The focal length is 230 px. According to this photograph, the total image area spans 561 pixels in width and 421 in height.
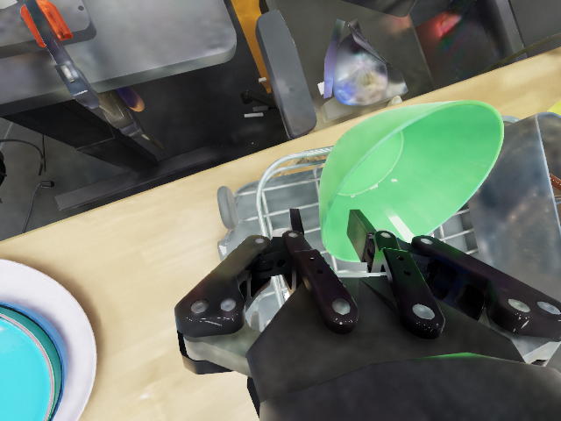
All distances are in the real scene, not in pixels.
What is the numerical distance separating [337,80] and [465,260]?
1.819 ft

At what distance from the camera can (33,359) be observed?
0.786 ft

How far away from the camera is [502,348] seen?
6.8 cm

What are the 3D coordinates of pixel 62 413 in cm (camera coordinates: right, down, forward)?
(-24.9, 23.2, 26.2)

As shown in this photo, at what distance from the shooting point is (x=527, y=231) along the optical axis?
0.265 m

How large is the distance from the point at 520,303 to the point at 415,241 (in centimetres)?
4.4

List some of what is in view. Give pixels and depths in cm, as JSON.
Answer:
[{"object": "light blue plate", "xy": [53, 378], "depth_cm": 23.2}, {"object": "light purple plate", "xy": [66, 306], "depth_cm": 26.7}, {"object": "green plate", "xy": [39, 336], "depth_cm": 23.7}]

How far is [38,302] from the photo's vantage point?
0.261m

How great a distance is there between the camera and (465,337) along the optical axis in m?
0.070

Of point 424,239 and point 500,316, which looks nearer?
point 500,316

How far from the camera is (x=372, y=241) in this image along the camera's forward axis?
130 mm

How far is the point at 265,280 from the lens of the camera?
0.125 meters

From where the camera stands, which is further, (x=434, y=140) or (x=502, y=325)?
(x=434, y=140)

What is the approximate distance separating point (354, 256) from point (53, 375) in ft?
1.085

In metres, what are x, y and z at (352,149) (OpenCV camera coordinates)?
(0.049, -0.041, 0.156)

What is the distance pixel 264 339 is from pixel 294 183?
0.225m

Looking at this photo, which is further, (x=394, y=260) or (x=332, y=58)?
(x=332, y=58)

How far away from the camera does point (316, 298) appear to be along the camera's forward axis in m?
0.078
